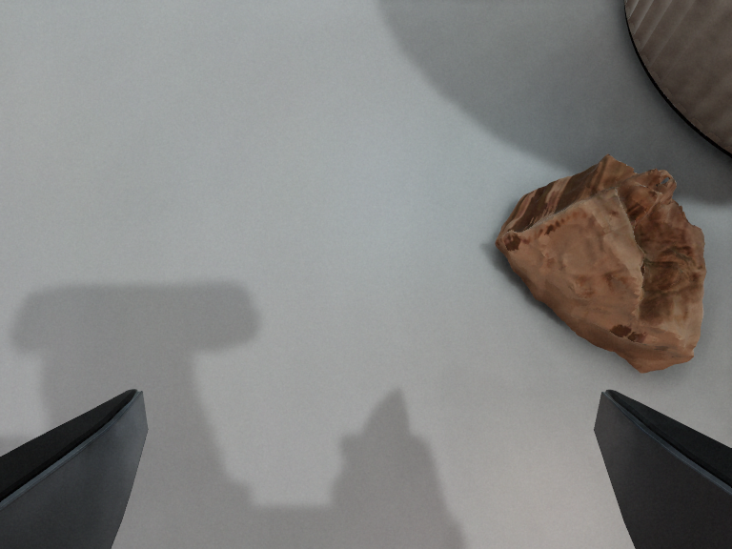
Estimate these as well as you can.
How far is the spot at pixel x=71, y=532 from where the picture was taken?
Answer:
The spot at pixel x=71, y=532 sits 3.1 inches from the camera.
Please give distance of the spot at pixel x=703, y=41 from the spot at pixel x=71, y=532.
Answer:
The distance of the spot at pixel x=703, y=41 from the spot at pixel x=71, y=532 is about 9.7 inches.
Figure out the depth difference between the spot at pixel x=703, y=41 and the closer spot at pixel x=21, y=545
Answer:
The spot at pixel x=703, y=41 sits deeper in the scene than the spot at pixel x=21, y=545, by 5.3 inches.
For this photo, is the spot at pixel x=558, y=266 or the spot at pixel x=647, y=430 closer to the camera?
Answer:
Between the spot at pixel x=558, y=266 and the spot at pixel x=647, y=430, the one closer to the camera is the spot at pixel x=647, y=430.
